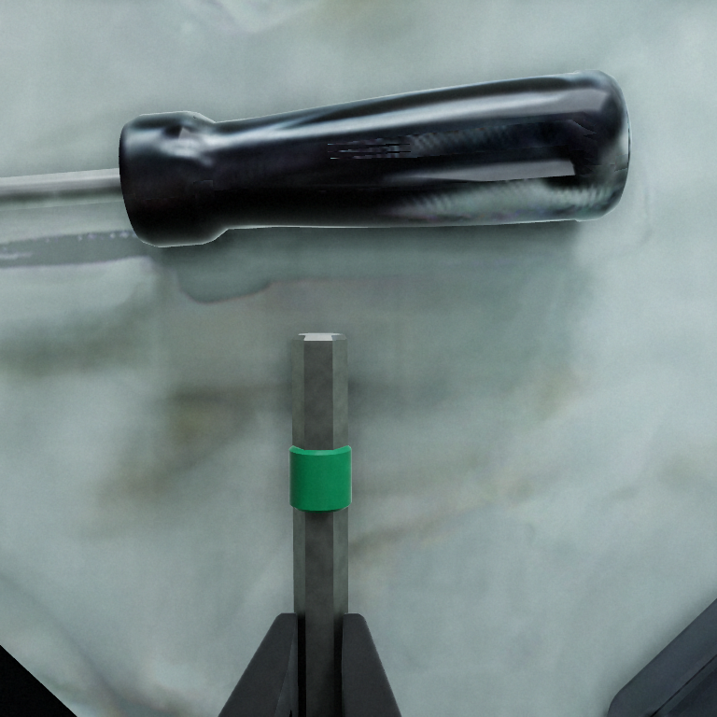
How much farther point (286, 235) is than point (283, 661) from the camera: 0.044 meters.
Relative to the camera, point (145, 310) sits at a depth of 0.160 meters.
The estimated depth of the black screwdriver located at (507, 165) from the camera is 0.134 meters.
Point (705, 428) has a depth from the camera of 0.161 meters.
In this image, the depth of point (613, 25) is roughly 0.155 meters.
The estimated depth of point (507, 281) from the camera is 0.159 meters.
